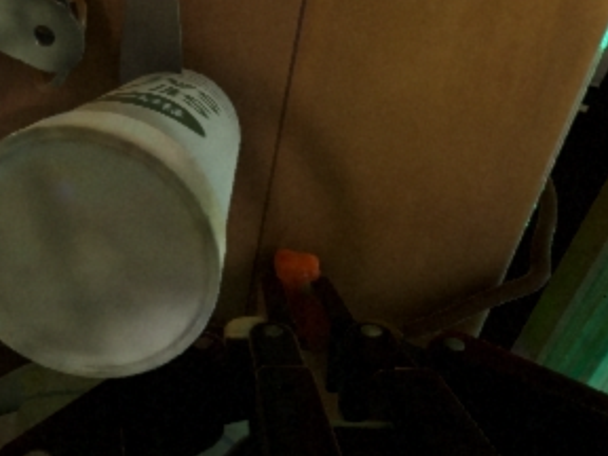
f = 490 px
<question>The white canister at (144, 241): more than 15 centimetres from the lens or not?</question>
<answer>No.</answer>
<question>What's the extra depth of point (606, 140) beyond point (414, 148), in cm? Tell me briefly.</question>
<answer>Point (606, 140) is 20.8 centimetres farther back.</answer>
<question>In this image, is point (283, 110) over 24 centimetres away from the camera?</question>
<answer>No.</answer>
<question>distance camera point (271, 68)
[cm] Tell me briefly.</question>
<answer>Maybe 14.9 centimetres.</answer>
